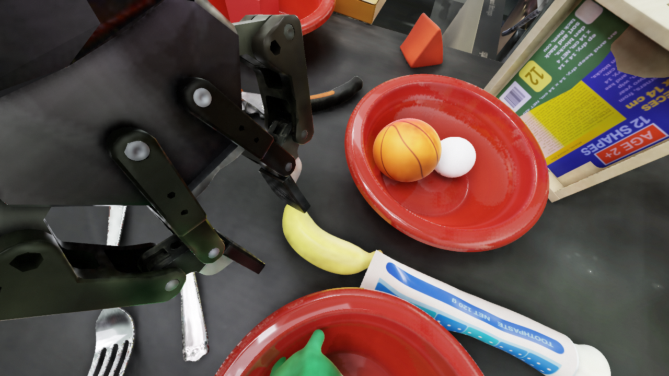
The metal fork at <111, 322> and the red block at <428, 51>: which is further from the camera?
red block

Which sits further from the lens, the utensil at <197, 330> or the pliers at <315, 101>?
pliers

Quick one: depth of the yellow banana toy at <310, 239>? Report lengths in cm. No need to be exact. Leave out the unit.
19

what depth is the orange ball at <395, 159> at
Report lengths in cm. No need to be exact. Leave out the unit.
21

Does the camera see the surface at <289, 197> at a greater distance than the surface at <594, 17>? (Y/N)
N

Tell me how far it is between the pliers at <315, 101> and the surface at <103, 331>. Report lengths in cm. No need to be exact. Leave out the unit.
26

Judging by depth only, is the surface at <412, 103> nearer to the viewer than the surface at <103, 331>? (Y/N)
N

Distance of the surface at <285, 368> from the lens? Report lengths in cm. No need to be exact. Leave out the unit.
14

